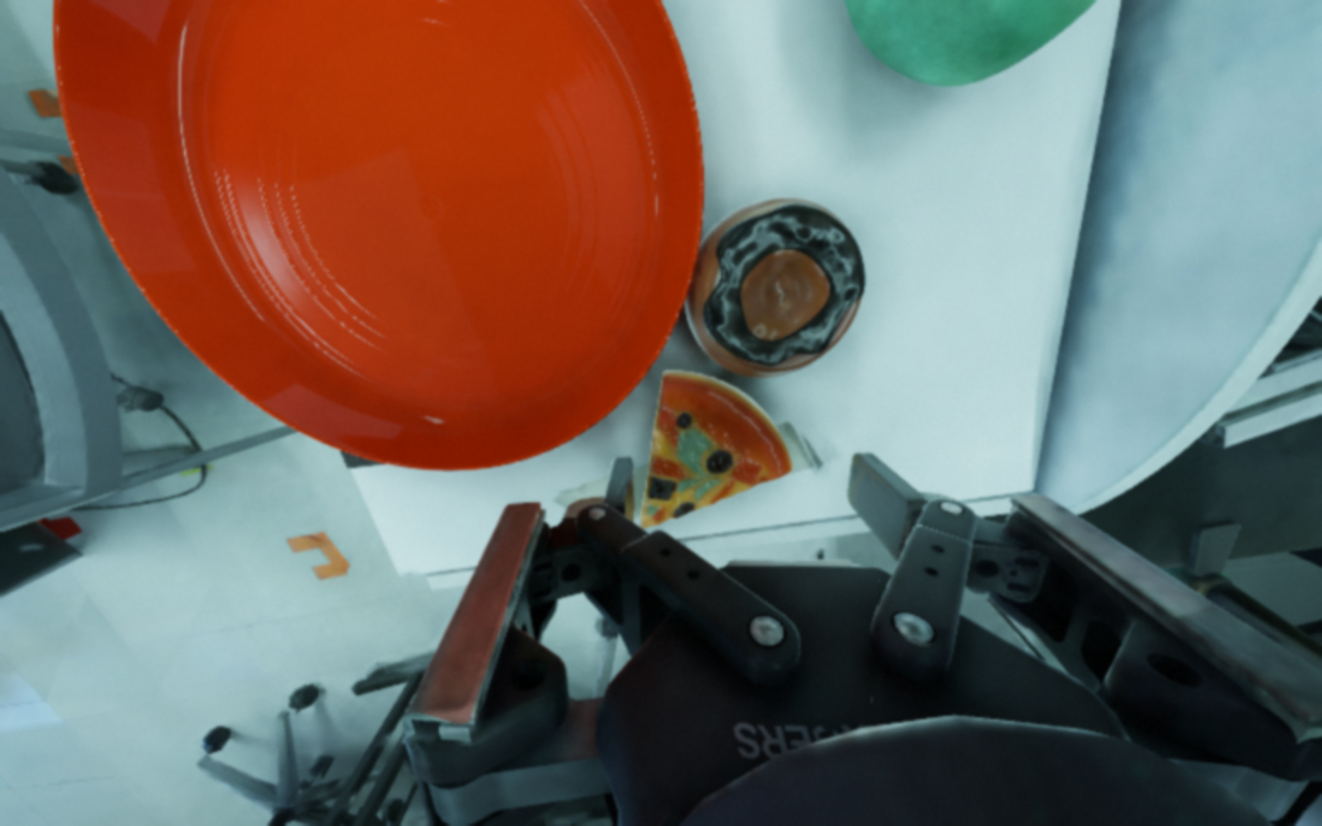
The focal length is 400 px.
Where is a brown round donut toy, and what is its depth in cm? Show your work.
Location: (789, 305)
Edge pixels: (754, 376), (799, 198)
Apparent size = √((799 - 754)² + (376 - 198)²) = 184 px
Physical size ≈ 5.6 cm
Distance = focal length · physical size / apparent size = 400 · 5.6 / 184 = 12.2 cm
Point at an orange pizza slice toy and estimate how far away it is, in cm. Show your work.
Location: (694, 472)
Edge pixels: (650, 447), (791, 468)
Apparent size = √((791 - 650)² + (468 - 447)²) = 143 px
Physical size ≈ 5.6 cm
Distance = focal length · physical size / apparent size = 400 · 5.6 / 143 = 15.7 cm
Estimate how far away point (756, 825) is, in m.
0.036
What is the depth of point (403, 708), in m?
1.140
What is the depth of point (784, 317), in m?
0.134
